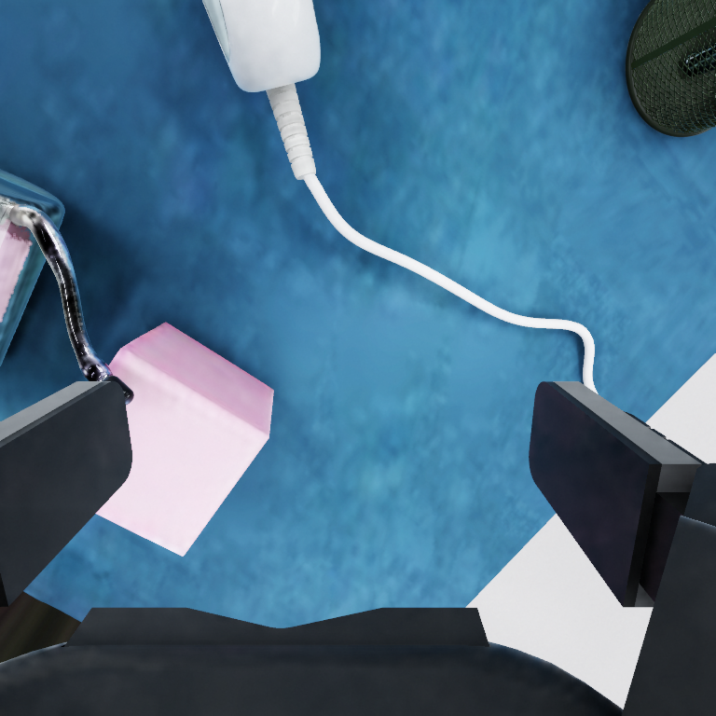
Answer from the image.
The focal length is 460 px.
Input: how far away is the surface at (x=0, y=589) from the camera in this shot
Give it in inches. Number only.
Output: 2.5
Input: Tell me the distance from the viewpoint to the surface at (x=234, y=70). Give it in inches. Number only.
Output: 6.7
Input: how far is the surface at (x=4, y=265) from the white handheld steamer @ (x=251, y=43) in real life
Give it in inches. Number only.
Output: 5.1
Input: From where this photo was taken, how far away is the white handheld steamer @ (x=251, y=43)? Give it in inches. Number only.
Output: 6.0
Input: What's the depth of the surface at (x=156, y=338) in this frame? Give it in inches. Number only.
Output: 8.4
